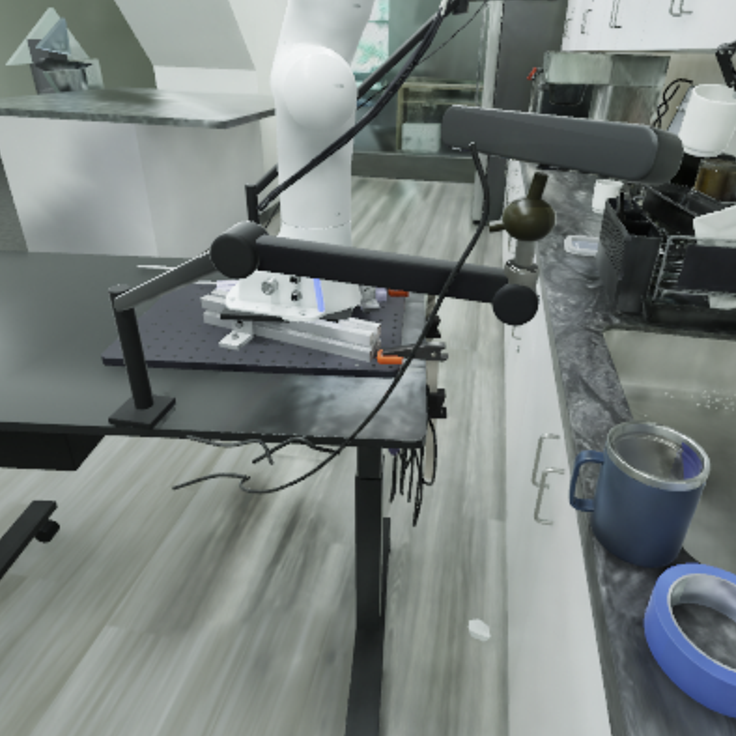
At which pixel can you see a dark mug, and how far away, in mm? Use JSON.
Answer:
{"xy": [634, 454], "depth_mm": 543}

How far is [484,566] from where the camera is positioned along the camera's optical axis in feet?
5.16

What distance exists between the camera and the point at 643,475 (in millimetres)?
465

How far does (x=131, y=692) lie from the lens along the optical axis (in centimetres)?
132.7

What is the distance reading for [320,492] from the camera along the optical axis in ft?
5.99

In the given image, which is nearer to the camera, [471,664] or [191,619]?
[471,664]

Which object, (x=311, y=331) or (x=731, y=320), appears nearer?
(x=311, y=331)

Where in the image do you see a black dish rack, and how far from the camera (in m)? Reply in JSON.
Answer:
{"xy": [686, 286], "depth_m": 0.888}

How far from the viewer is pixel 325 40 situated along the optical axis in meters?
0.72

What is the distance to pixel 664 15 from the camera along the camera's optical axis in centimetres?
128.9

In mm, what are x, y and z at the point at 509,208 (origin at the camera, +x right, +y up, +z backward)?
(98, 112, -353)

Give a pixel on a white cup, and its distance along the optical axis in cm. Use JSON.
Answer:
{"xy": [697, 139], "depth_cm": 76.9}

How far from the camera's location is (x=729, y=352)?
0.92 m

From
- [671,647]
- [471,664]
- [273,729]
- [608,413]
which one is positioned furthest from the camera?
[471,664]

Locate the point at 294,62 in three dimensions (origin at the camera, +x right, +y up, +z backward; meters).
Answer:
(-0.089, 0.379, -0.630)

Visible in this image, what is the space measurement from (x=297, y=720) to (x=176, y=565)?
1.817 feet

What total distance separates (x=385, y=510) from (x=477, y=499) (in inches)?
11.92

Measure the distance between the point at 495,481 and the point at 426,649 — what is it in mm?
631

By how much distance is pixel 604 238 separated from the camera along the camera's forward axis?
3.532ft

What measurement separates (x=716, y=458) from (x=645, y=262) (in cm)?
34.5
